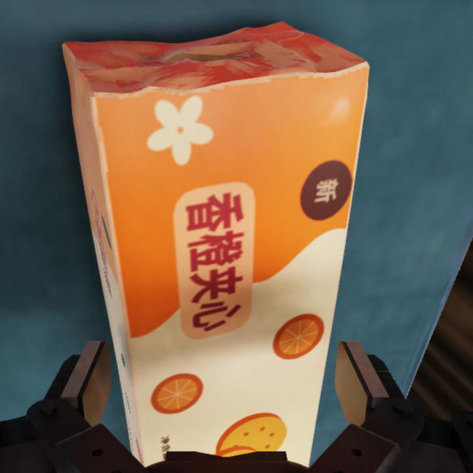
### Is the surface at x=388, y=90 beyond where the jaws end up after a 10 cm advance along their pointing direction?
no

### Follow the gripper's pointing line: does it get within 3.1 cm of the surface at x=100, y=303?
no

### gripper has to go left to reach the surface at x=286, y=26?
no

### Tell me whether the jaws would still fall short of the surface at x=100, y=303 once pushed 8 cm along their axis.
no

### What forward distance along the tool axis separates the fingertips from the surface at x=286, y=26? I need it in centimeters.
3.5 cm

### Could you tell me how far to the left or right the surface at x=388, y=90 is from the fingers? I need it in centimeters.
right by 7.5 cm

